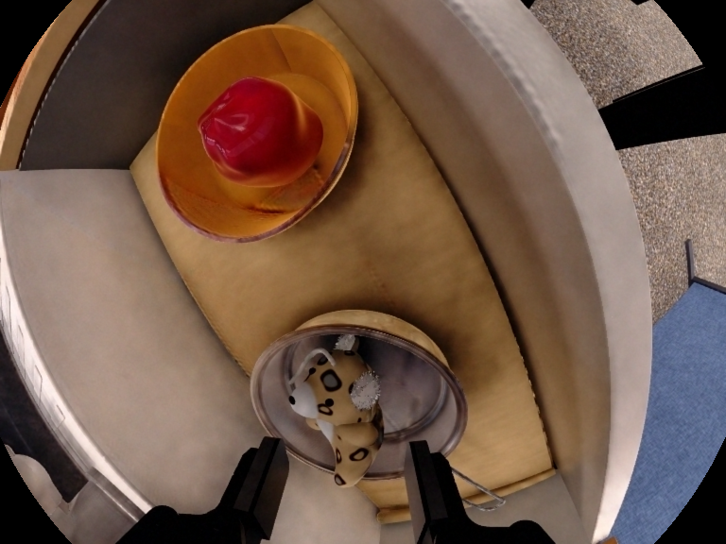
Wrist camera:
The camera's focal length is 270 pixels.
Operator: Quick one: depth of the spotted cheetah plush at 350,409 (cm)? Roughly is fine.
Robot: The spotted cheetah plush at 350,409 sits about 9cm away.
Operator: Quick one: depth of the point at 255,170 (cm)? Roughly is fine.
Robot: The point at 255,170 sits about 8cm away.
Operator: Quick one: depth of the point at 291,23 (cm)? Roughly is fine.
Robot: The point at 291,23 sits about 9cm away.
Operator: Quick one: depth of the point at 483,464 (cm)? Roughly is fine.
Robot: The point at 483,464 sits about 14cm away.
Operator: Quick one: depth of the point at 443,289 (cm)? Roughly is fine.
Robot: The point at 443,289 sits about 11cm away.
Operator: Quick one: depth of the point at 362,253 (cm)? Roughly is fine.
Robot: The point at 362,253 sits about 12cm away.
